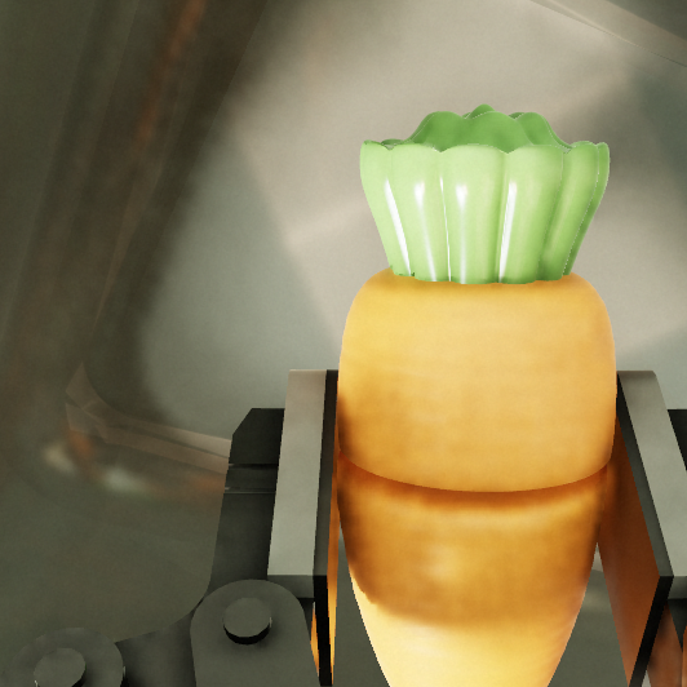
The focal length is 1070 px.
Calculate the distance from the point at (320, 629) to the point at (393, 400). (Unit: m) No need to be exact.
about 0.03 metres
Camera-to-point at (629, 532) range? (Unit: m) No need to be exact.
about 0.13 metres
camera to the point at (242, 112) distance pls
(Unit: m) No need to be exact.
about 0.18 metres
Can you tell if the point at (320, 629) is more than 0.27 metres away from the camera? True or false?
false
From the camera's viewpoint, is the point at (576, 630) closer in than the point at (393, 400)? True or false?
false
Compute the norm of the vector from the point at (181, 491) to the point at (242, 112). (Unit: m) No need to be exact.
about 0.08 metres
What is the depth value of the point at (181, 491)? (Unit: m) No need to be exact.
about 0.22 metres
